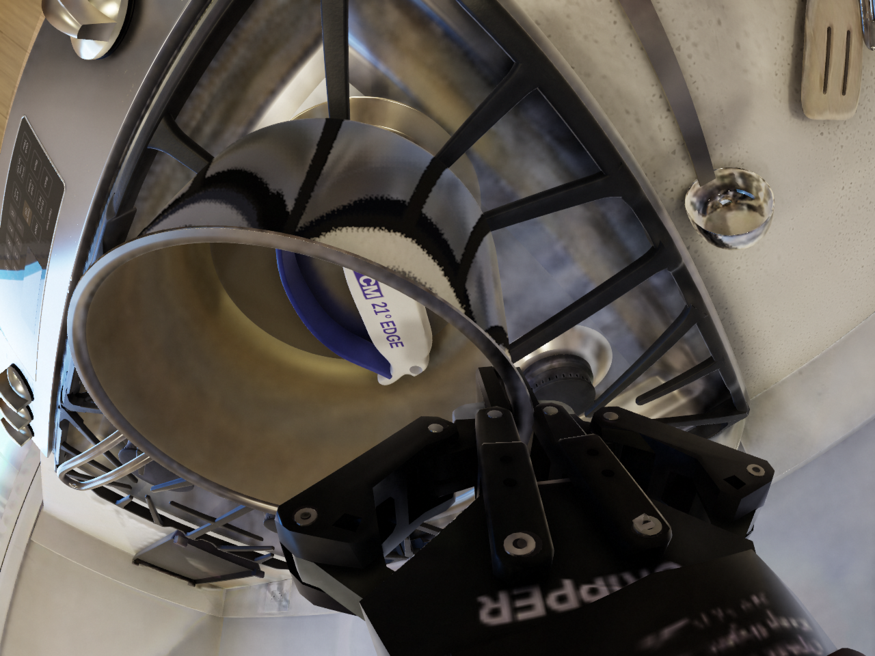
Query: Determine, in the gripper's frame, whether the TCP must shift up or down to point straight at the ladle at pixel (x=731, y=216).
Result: up
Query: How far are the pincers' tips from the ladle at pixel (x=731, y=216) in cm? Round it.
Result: 20 cm
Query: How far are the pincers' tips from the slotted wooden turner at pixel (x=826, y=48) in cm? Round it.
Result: 29 cm
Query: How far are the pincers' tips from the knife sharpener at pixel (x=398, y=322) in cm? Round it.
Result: 6 cm
